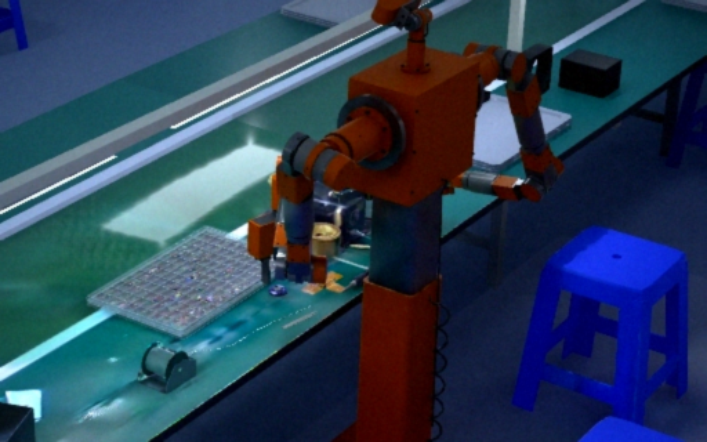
the clear plastic tray near (149, 311) depth value (m)	4.07
the spot at pixel (198, 274) depth value (m)	4.24
the solder spool holder near (159, 376) depth value (m)	3.84
